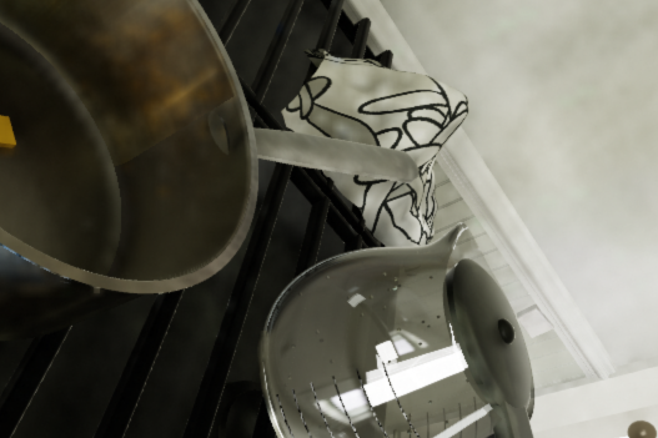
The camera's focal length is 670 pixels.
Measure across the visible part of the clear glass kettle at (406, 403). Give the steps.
Actual size ≈ 15.5 cm
Opposite edges: (278, 437), (531, 371)
Apparent size = √((531 - 278)² + (437 - 371)²) = 261 px
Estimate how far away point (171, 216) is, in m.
0.34
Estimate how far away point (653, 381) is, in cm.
126.1
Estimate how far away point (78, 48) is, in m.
0.35
